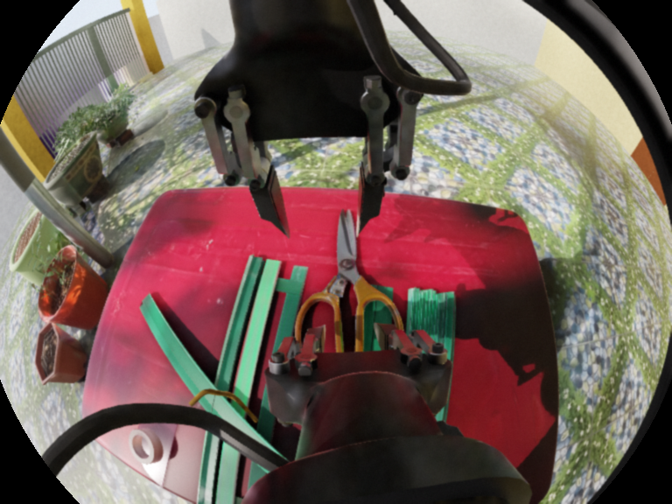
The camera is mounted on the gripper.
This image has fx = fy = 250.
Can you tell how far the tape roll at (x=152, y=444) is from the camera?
approx. 0.149 m

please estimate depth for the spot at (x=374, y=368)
approx. 0.108 m

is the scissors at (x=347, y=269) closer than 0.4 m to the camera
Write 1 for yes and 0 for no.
1

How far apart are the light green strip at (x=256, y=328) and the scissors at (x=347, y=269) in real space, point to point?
approx. 0.113 m

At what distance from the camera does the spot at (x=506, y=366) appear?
approx. 0.204 m

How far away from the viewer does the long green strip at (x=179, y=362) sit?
approx. 0.211 m

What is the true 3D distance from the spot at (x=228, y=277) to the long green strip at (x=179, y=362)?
approx. 0.115 m

